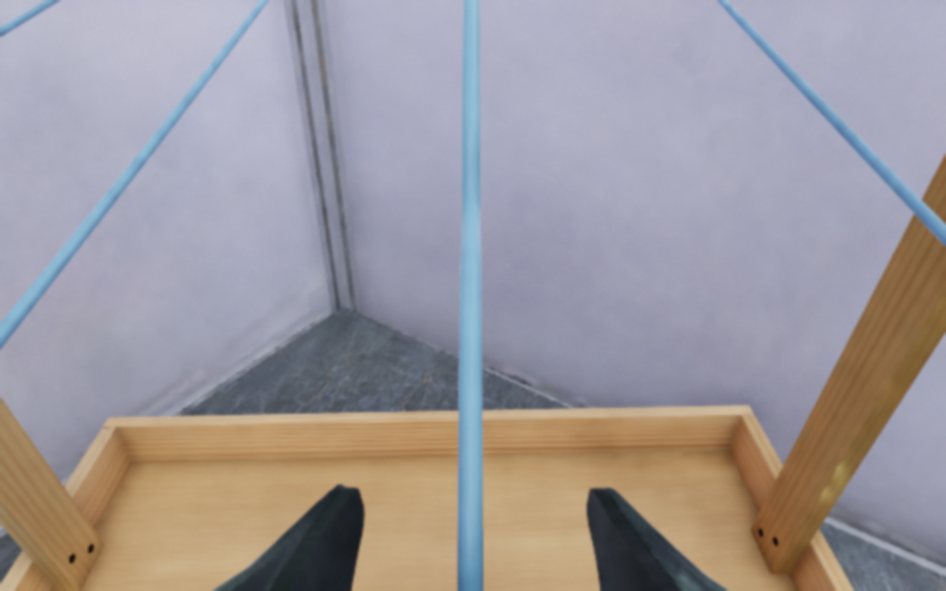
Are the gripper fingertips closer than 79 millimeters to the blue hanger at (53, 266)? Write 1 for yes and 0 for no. 0
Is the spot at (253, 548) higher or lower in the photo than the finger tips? lower
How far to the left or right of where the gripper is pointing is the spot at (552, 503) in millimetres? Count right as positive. +68
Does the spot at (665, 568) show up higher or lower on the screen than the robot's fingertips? lower
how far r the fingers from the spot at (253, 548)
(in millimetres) 431
